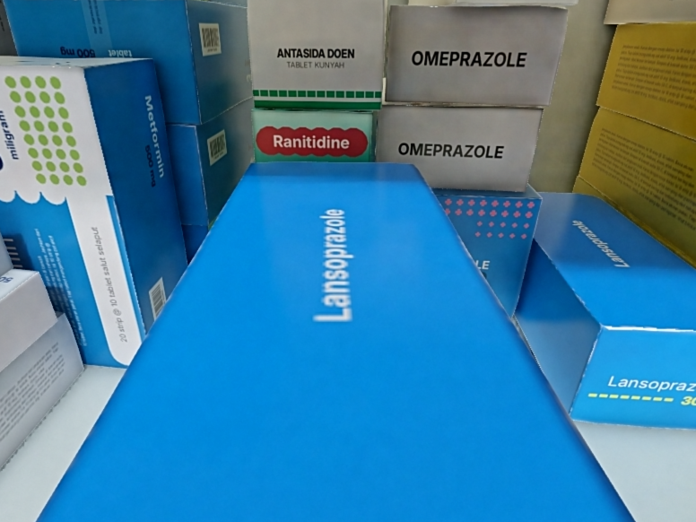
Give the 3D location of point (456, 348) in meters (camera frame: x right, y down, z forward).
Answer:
(0.021, 0.017, 0.086)

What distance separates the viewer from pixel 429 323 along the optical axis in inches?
3.68

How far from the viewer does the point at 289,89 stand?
228 mm

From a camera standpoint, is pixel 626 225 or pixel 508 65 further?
pixel 626 225

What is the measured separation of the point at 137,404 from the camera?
71 millimetres

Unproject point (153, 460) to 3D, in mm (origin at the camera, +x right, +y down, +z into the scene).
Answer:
(-28, 29, 62)

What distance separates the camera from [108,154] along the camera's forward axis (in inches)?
7.67

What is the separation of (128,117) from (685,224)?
310 millimetres

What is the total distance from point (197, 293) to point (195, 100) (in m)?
0.177

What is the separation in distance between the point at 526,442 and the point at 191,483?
0.048 metres

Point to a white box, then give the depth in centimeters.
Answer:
(326, 66), 22.1 centimeters

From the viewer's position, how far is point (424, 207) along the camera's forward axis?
0.500ft

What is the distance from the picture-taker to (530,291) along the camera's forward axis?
28.0cm

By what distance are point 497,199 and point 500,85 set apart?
63 mm

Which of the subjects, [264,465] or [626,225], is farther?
[626,225]

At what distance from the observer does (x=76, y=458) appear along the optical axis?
0.203ft

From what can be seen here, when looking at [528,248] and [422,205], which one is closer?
[422,205]

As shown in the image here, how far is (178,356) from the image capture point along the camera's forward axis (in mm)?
82
